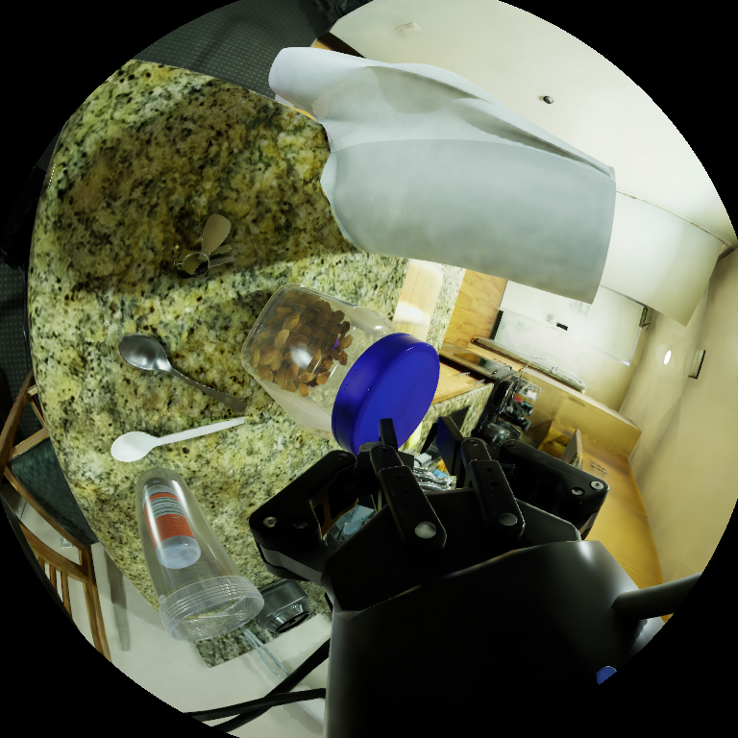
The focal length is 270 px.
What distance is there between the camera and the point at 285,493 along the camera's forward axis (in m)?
0.086

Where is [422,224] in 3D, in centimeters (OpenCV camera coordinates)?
(4.9, -13.2, 21.8)

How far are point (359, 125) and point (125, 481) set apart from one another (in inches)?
18.47

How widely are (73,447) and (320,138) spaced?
0.429 meters

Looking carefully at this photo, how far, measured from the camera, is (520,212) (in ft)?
0.484

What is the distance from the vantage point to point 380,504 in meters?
0.099

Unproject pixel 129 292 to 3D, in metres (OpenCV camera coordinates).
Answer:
(-0.211, -0.067, 0.164)

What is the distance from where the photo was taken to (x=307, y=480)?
9.5 cm

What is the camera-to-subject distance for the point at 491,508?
0.069m

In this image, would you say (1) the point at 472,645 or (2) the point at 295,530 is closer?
(1) the point at 472,645

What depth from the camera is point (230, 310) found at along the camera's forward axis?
0.249 metres

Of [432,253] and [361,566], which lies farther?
[432,253]

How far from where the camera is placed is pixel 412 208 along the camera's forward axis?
0.208 meters

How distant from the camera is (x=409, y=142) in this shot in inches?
6.75

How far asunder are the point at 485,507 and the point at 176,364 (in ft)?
0.924

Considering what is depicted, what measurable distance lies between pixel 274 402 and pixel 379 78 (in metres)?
0.376

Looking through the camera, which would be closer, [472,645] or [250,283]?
[472,645]
